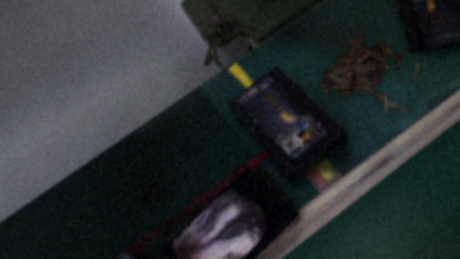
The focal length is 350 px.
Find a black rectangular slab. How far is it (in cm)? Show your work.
Position in the image: (439, 2)
Endpoints: (418, 20), (458, 6)
Size in the image = √((458 - 418)² + (20 - 6)²) = 42 px
True size ≈ 8.0 cm
Distance = focal length × true size / size in the image = 350 × 8.0 / 42 = 66.7 cm
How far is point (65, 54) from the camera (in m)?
2.045
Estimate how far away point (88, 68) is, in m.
1.950
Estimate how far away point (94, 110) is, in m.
1.802
